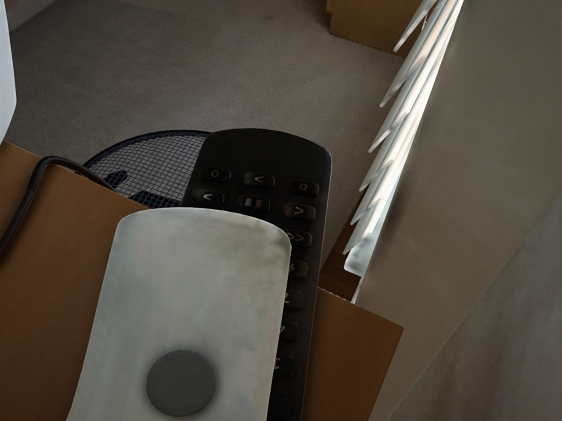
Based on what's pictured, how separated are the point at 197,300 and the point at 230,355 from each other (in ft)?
0.05

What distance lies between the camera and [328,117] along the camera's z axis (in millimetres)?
1339

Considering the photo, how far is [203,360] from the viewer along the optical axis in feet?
0.36

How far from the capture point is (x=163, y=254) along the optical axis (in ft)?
0.42

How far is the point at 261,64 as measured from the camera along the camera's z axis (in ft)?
4.78

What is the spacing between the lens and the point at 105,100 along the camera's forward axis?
1.33 m

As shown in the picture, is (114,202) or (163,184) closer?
(114,202)

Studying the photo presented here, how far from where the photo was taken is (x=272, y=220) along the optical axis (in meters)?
0.17

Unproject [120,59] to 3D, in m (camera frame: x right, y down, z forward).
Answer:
(-0.438, -0.410, 1.433)

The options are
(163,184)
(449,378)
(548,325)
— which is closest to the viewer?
(548,325)

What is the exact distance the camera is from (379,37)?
4.908 ft

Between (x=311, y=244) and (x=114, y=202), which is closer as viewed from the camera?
(x=311, y=244)

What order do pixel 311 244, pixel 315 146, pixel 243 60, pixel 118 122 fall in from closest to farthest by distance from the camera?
pixel 311 244 → pixel 315 146 → pixel 118 122 → pixel 243 60

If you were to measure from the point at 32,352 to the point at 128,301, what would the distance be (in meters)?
0.06

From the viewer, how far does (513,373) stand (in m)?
0.15

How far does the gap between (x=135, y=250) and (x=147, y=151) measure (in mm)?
1151

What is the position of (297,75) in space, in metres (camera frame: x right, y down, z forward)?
(0.046, -0.369, 1.435)

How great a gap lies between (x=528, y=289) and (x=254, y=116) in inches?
47.07

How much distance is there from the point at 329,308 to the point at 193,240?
0.213ft

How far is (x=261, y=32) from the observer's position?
5.071ft

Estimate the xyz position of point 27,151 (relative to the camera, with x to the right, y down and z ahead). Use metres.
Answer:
(-0.101, -0.023, 0.211)

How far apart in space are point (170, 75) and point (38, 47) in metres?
0.38

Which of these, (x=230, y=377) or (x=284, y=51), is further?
(x=284, y=51)
